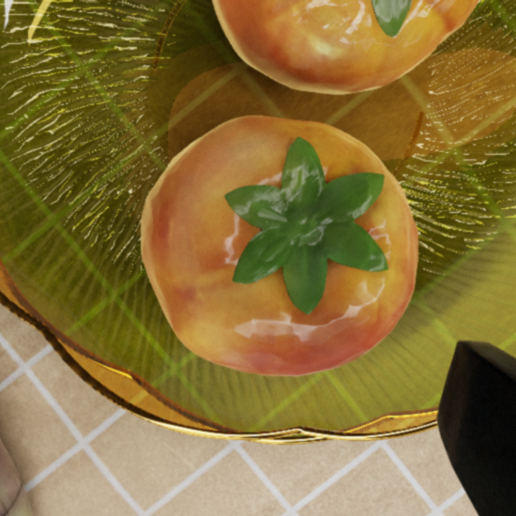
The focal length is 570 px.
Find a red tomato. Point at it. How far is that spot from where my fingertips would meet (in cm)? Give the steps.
Where the fingertips would meet: pixel (214, 378), depth ~ 12.2 cm
Red tomato: pixel (251, 210), depth ~ 14.8 cm
Ahead = object depth - fingertip depth = 14.8 - 12.2 = 2.6 cm
Right of the fingertips ~ 1.0 cm
Down from the fingertips ~ -3.9 cm
Straight-line distance = sqrt(ahead**2 + right**2 + down**2) = sqrt(2.6**2 + 1.0**2 + (-3.9)**2) = 4.8 cm
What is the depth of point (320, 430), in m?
0.190
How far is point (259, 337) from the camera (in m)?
0.152
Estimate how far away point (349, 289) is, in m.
0.150
